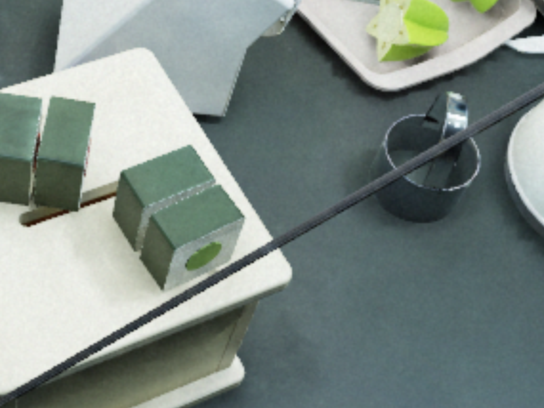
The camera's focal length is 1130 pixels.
* **far object the point at (x=287, y=227) vs the cucumber sushi slice at (x=172, y=246):** point at (x=287, y=227)
* **farther target (the green half star fruit at (x=428, y=23), the dark green sushi roll at (x=16, y=111)):** green half star fruit
* **real distance the green half star fruit at (x=428, y=23) to the cucumber sushi slice at (x=172, y=246) (millimeters):** 336
* **the point at (x=71, y=136) depth estimate (millimeters):** 484
* **the point at (x=283, y=122) z distance from camera (millimeters):** 709
* **viewer distance to the point at (x=86, y=279) (millimeters):** 488
